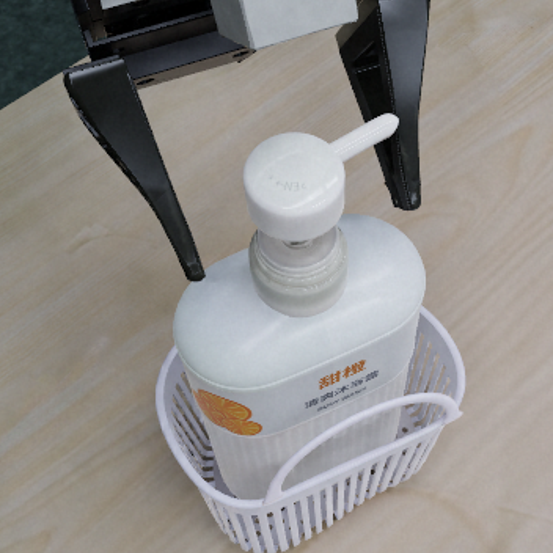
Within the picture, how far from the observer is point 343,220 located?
35.3cm

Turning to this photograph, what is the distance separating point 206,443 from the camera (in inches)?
19.49

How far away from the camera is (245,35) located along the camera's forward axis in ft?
0.751

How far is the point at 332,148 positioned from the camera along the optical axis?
0.944ft

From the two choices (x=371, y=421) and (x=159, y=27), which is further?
(x=371, y=421)

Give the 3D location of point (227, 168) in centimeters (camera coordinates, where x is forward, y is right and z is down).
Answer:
(59.7, -3.1, -6.9)

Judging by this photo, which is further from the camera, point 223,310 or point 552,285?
point 552,285

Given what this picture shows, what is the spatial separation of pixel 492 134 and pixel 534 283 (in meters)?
0.116

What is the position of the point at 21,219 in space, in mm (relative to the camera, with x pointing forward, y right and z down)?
(584, -158, -35)

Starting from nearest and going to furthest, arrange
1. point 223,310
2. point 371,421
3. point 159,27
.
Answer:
1. point 159,27
2. point 223,310
3. point 371,421

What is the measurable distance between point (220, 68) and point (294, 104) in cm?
6.0

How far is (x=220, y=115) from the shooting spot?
620 mm

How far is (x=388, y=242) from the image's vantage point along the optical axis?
34.8 centimetres

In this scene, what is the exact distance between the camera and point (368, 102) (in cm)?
34.5

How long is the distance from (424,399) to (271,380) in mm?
72

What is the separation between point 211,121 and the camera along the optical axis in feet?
2.027

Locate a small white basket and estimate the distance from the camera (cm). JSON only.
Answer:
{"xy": [231, 512], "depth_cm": 40.4}

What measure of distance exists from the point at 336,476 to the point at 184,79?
338 mm
